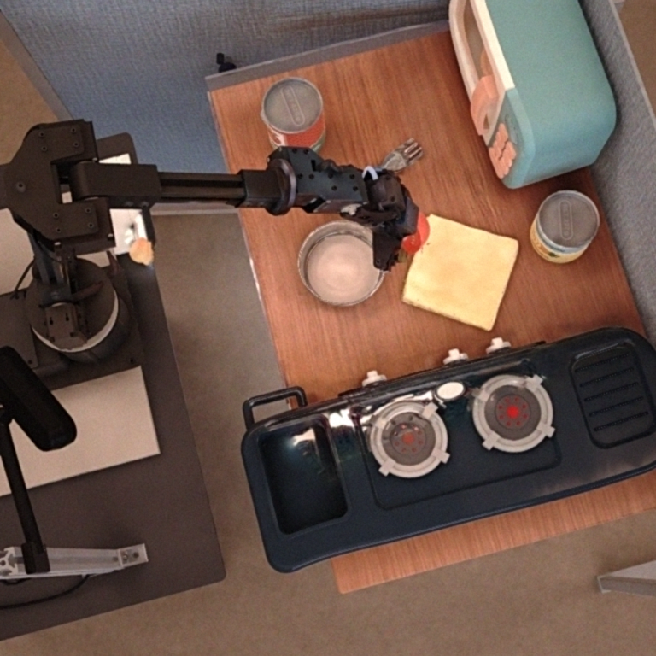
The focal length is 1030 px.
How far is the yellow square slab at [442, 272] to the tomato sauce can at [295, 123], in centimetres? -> 23.2 centimetres.
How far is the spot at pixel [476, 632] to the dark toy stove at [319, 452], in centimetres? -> 80.4 centimetres.
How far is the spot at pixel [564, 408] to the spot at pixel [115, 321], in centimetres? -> 47.3 centimetres.
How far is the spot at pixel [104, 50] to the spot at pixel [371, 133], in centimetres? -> 40.7 centimetres.
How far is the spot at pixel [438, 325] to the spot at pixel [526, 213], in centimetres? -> 16.5 centimetres.
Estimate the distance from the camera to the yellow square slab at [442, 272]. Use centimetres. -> 114.4 centimetres.
